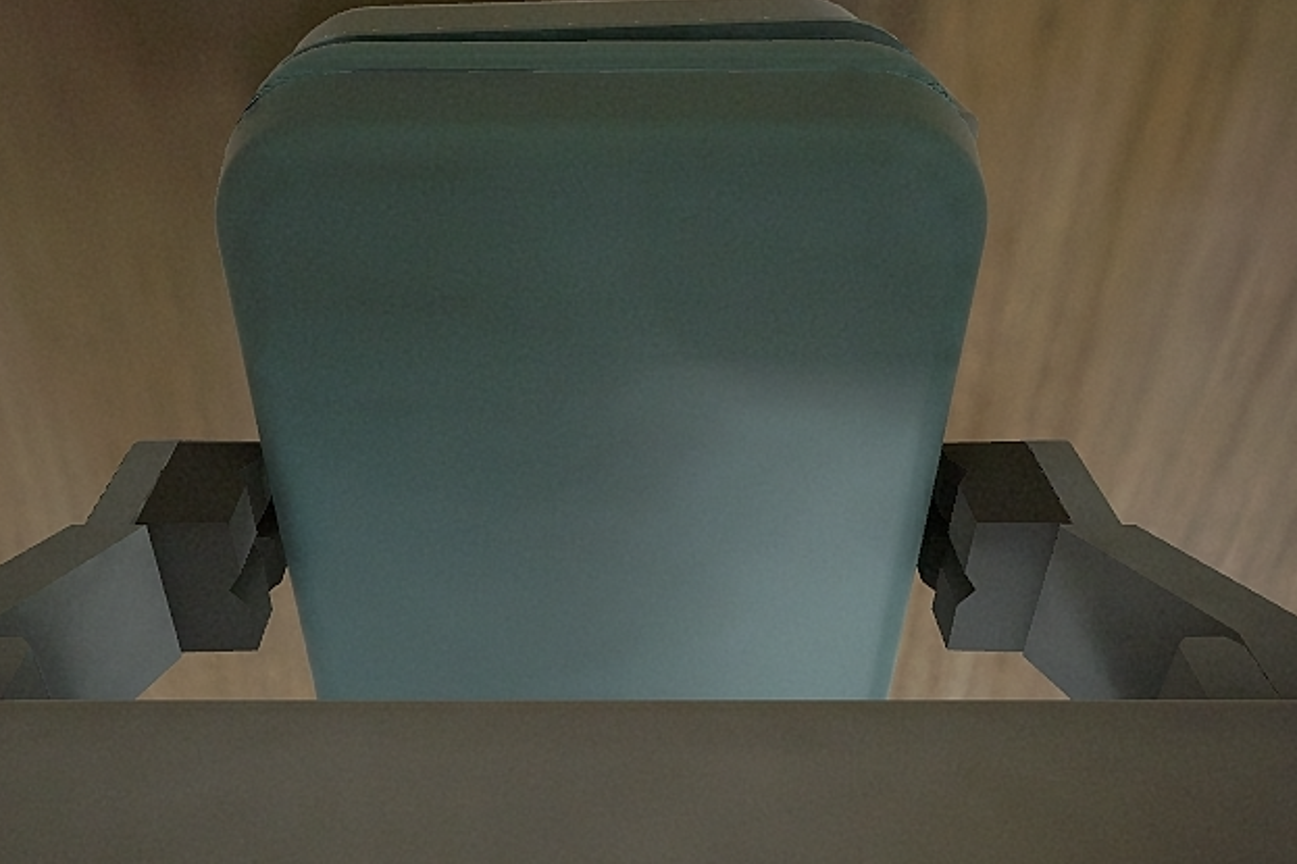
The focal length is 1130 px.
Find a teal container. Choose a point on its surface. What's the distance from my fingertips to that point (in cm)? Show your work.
Where the fingertips would meet: pixel (601, 481), depth ≈ 13.3 cm
Teal container: pixel (652, 452), depth ≈ 11.9 cm
Ahead = object depth − fingertip depth = 11.9 − 13.3 = -1.4 cm
Right of the fingertips ≈ 0.5 cm
Down from the fingertips ≈ -0.4 cm
Straight-line distance = √(ahead² + right² + down²) = √((-1.4)² + 0.5² + (-0.4)²) = 1.5 cm
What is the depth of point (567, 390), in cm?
11.4
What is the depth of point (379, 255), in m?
0.106
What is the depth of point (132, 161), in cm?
15.7
